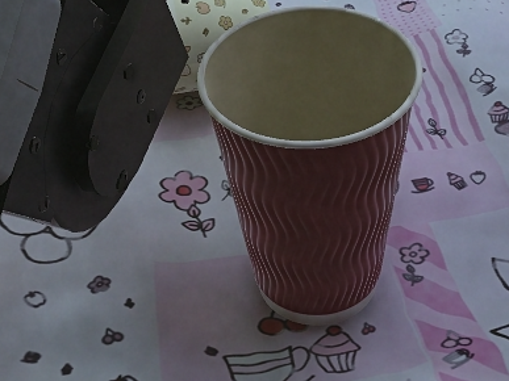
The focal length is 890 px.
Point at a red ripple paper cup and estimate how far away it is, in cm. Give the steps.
Location: (304, 67)
Edges: (262, 295), (325, 5)
Apparent size = sqrt((325 - 262)**2 + (295 - 5)**2) = 297 px
Actual size ~ 13.7 cm
Depth = focal length * actual size / apparent size = 890 * 13.7 / 297 = 41.1 cm
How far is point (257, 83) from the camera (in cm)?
39.9
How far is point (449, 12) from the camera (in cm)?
59.2
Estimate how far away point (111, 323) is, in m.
0.41
